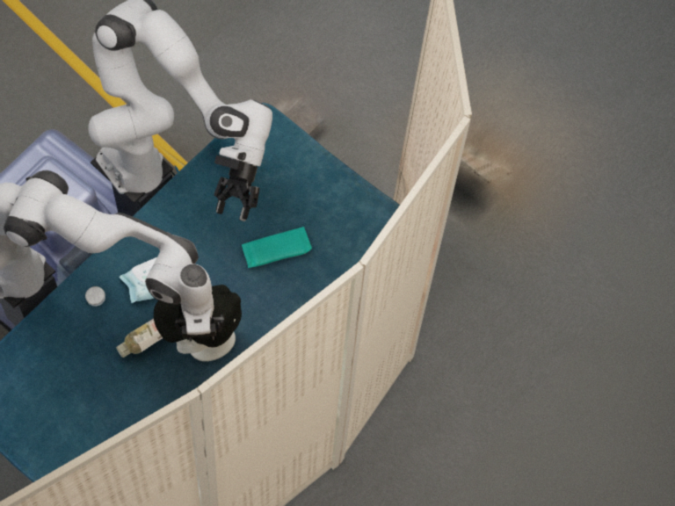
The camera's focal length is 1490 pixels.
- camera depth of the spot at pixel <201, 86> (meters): 4.3
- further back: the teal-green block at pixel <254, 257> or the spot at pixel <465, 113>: teal-green block at pixel <254, 257>
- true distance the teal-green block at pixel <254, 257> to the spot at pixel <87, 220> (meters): 0.8
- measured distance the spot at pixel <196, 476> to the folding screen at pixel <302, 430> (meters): 0.5
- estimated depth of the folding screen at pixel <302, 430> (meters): 4.4
